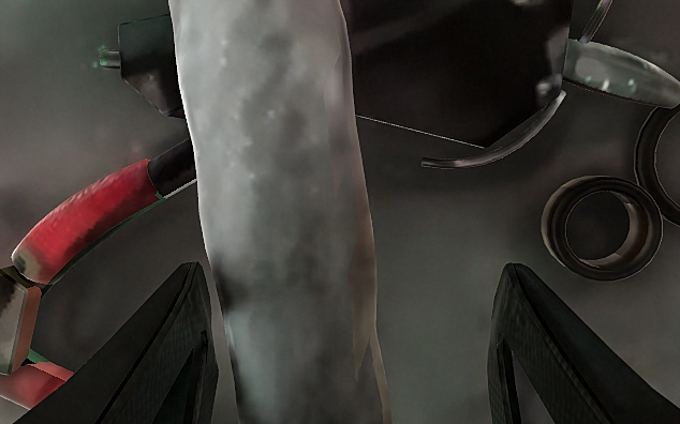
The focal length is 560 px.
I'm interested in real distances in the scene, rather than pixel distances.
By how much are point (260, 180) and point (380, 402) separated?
4.5cm

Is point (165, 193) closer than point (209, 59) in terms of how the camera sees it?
No

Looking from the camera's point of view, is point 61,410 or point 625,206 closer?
point 61,410

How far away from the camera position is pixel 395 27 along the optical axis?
0.153 metres

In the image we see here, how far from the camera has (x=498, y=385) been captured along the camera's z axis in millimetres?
96

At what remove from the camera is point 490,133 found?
0.152 m

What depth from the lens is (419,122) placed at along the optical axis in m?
0.154

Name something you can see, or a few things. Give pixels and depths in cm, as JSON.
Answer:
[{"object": "short hollow cylinder", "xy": [640, 236], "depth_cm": 16.0}]

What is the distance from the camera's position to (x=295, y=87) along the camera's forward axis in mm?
88

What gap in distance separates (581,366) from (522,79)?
9.7cm

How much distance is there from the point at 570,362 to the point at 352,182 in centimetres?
4.4

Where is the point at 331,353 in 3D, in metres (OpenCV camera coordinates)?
(-0.001, 0.024, 0.093)

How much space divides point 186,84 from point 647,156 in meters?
0.135

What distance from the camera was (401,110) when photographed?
15.5 centimetres

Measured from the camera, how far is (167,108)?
0.168 m

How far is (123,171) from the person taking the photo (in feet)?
0.572

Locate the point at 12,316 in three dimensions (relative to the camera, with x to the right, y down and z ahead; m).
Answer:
(-0.106, 0.034, 0.180)

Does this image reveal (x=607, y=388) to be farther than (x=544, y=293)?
No
